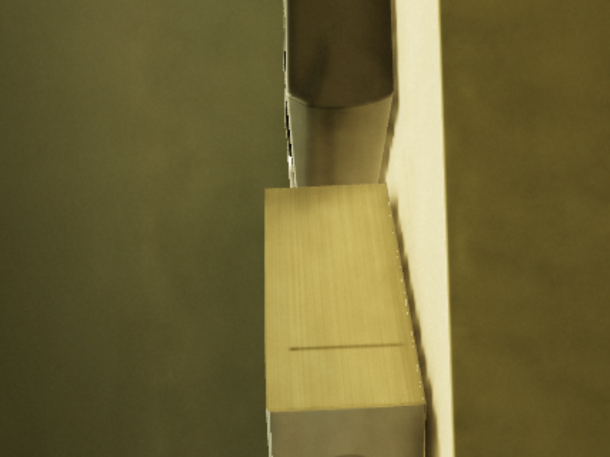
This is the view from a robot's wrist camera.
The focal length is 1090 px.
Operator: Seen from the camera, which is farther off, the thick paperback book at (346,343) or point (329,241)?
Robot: Looks like point (329,241).
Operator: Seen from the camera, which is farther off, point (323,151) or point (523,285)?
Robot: Looks like point (323,151).
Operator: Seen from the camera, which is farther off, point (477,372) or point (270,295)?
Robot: Looks like point (270,295).
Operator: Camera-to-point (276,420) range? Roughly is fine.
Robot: Roughly 19 cm from the viewpoint.
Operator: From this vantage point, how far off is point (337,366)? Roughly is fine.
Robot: Looks like 20 cm.
